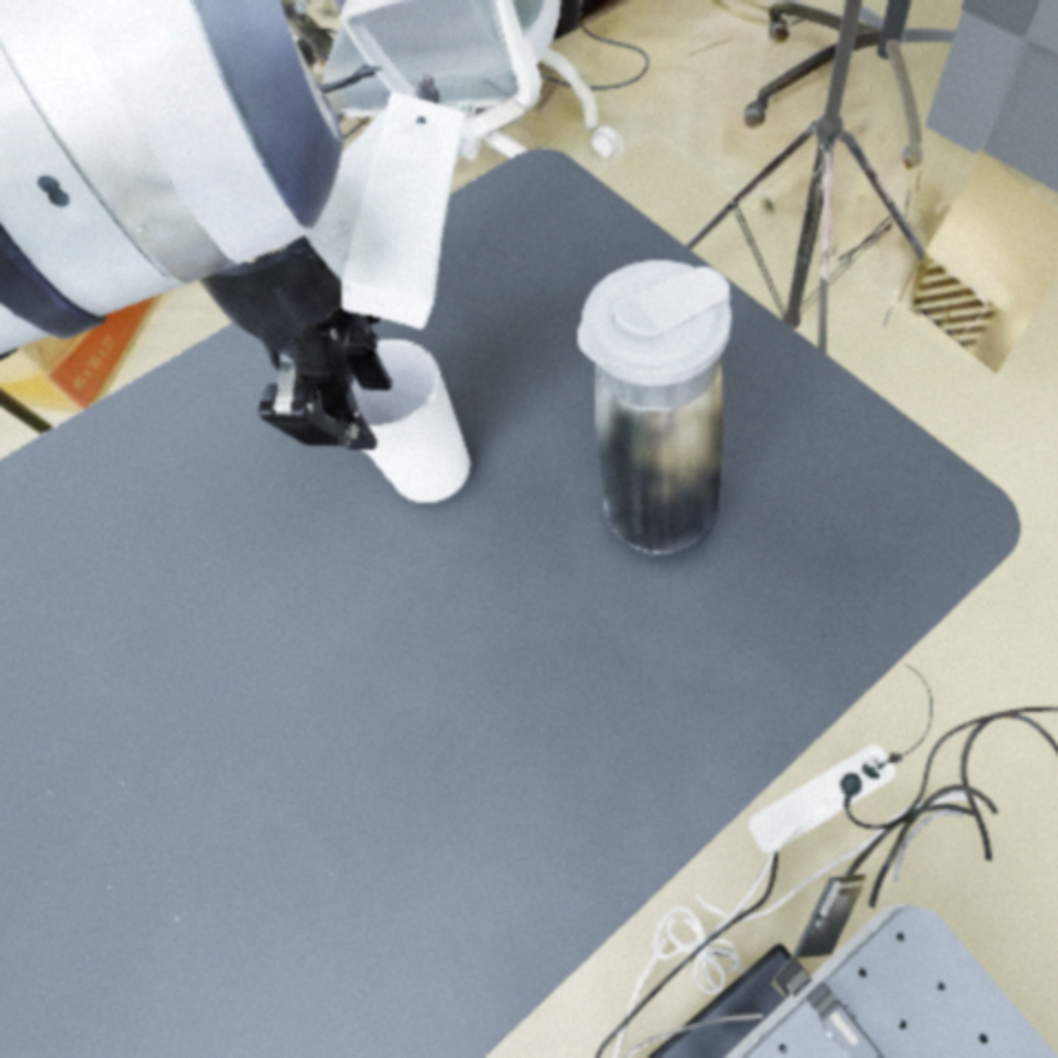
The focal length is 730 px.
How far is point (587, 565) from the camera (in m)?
0.615
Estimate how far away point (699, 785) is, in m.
0.532
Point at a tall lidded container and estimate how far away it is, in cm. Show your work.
Position in the image: (673, 488)
Opposite edges: (599, 456), (720, 456)
Apparent size = 720 - 599 = 121 px
Real size: about 8.6 cm
Depth = focal length * real size / apparent size = 730 * 8.6 / 121 = 51.9 cm
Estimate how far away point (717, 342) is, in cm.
41.6
